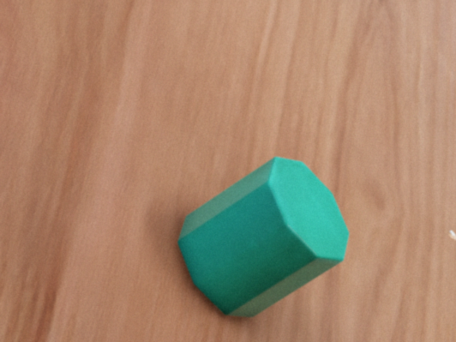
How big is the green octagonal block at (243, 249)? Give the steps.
Real size ≈ 5.5 cm
Edge pixels: (193, 281), (332, 194)
Size in pixels = √((332 - 193)² + (281 - 194)²) = 164 px
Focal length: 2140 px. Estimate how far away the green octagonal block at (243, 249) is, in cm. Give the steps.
Depth = focal length × real size / size in pixels = 2140 × 5.5 / 164 = 71.8 cm
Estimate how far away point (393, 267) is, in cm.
80.0
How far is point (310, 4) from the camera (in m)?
0.86
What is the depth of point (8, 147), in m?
0.64
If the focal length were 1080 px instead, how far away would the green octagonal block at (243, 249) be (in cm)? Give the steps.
Depth = focal length × real size / size in pixels = 1080 × 5.5 / 164 = 36.2 cm
